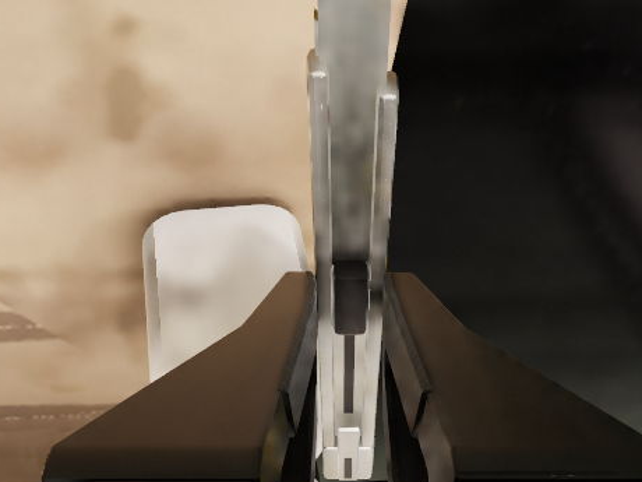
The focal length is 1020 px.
### depth of the silver craft knife at (359,16)
I need it in cm.
Roughly 11.6 cm

### please estimate depth for the surface at (131,440)
I need it in cm.
Roughly 9.9 cm

### Give the depth of the surface at (94,78) relative to the camera. I need it in cm.
Roughly 32.5 cm

